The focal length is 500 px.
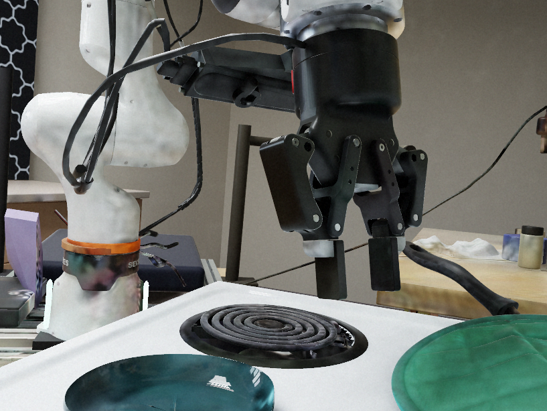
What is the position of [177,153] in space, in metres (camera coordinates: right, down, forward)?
(-0.158, -0.085, 0.816)

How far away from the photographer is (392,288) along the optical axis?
34.2 centimetres

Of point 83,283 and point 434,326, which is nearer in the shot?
point 434,326

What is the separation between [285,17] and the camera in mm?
324

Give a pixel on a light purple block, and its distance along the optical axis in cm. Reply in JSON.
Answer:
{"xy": [30, 278], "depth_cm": 93.4}

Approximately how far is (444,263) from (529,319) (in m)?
0.10

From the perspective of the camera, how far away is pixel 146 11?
763 millimetres

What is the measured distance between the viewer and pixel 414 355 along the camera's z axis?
41.9cm

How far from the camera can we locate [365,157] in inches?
13.23

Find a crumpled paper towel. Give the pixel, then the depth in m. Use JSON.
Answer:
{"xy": [456, 249], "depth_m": 1.218}

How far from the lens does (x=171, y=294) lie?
124.6 cm

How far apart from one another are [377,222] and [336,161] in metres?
0.07

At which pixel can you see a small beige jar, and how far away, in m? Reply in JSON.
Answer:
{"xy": [525, 261], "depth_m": 1.084}

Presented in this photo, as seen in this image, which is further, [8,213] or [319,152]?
[8,213]

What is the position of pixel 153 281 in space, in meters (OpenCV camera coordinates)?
(-0.265, 0.167, 1.098)

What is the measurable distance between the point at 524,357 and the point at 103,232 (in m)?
0.60

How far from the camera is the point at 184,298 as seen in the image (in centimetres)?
60.5

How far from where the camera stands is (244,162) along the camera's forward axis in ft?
4.38

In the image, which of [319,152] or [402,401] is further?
[402,401]

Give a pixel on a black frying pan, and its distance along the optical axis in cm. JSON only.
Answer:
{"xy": [500, 302], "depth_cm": 46.3}

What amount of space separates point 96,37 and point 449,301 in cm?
68.8
